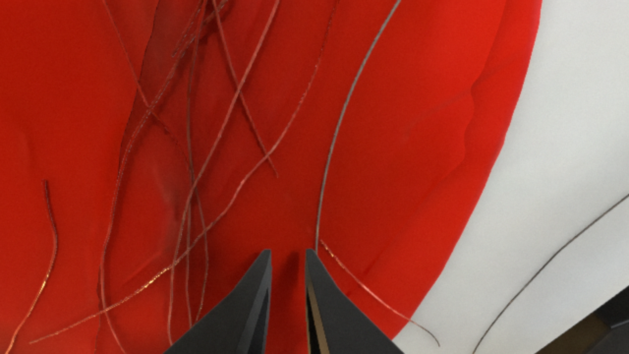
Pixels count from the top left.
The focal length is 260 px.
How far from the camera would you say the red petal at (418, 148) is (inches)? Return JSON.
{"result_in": 4.2}
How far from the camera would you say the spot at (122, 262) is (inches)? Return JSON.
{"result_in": 5.0}
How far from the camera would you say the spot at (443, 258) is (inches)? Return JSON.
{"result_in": 5.5}
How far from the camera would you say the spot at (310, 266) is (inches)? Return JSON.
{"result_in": 3.5}
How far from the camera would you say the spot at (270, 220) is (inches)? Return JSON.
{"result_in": 4.7}
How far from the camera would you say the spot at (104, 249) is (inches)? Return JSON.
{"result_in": 4.6}
